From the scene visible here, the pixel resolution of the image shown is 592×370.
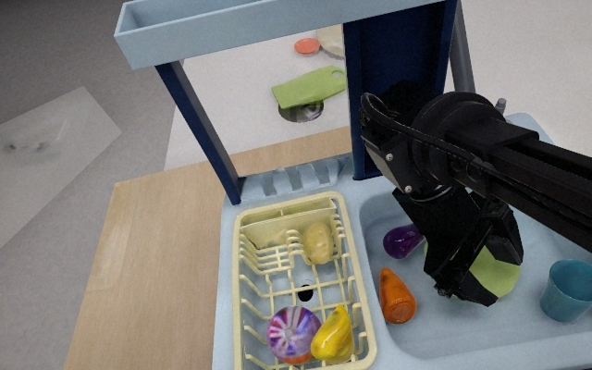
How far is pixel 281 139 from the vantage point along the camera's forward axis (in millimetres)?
646

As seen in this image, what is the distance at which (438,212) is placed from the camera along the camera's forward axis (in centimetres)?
28.6

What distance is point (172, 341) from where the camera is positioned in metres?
0.45

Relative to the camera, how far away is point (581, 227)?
0.12 metres

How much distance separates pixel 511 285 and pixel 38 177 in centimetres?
197.0

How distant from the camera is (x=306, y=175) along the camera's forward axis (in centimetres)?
37.9

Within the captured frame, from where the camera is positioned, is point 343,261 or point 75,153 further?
point 75,153

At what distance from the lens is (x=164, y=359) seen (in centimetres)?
43.6

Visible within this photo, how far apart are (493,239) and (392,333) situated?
11.9cm

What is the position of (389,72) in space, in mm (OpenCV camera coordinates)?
(79, -94, 322)

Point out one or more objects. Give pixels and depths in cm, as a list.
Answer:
- yellow round toy food (313, 238): 35.7 cm
- glossy yellow toy food (339, 350): 29.9 cm
- blue cup (576, 291): 32.6 cm
- purple eggplant (403, 238): 36.5 cm
- flat green slab (320, 79): 72.2 cm
- orange carrot (394, 291): 33.5 cm

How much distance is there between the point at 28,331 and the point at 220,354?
1.35 meters

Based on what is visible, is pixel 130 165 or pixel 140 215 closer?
pixel 140 215

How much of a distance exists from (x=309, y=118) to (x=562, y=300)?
45.9cm

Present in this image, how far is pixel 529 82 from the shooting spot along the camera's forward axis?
65.4 centimetres

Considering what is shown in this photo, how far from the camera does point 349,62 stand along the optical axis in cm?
28.6

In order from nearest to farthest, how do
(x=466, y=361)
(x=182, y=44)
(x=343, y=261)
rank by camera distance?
1. (x=182, y=44)
2. (x=466, y=361)
3. (x=343, y=261)

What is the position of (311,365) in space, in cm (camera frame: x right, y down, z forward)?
(1.3, 15.6, 33.2)
